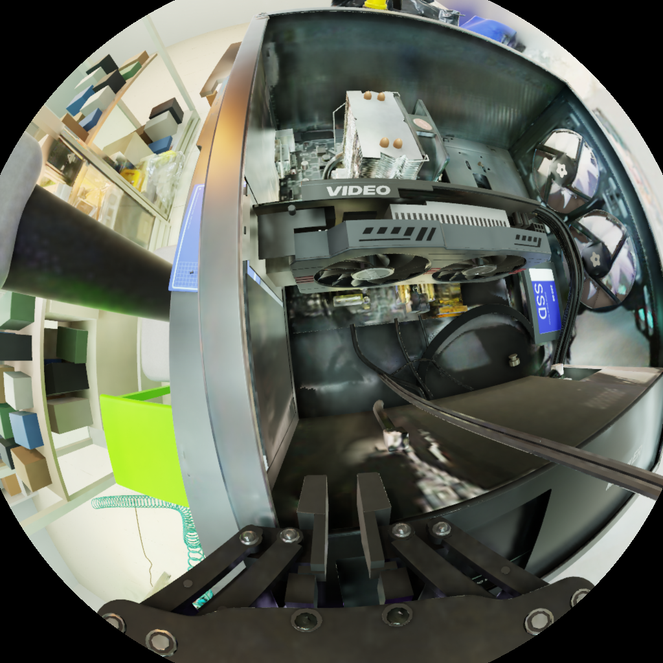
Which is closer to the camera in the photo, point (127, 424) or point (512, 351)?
point (512, 351)

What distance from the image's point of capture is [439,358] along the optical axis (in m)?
0.227

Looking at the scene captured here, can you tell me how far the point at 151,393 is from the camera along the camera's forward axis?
75.8cm

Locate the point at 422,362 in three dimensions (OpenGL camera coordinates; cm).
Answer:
(8.3, -2.9, -22.0)

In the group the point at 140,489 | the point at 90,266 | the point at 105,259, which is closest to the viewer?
the point at 90,266

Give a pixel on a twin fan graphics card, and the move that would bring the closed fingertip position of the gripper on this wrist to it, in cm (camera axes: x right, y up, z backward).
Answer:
(444,233), offset (5.7, 10.8, -4.1)

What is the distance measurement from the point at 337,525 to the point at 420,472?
0.048 m

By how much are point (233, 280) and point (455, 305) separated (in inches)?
8.67

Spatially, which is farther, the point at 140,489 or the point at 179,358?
the point at 140,489

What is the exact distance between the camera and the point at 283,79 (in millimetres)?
158

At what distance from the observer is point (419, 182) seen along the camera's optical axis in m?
0.109

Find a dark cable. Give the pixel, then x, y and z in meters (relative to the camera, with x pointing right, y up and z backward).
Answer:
(514, 437), at (0.056, -0.032, -0.058)

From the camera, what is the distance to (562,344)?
21.4 centimetres

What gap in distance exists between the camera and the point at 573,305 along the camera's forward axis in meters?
0.192

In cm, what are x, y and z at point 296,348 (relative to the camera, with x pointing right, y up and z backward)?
(-3.2, -1.5, -22.5)

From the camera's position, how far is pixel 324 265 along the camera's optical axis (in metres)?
0.135

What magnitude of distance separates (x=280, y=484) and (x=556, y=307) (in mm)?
346

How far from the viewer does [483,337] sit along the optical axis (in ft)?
0.752

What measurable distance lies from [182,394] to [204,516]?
0.538ft
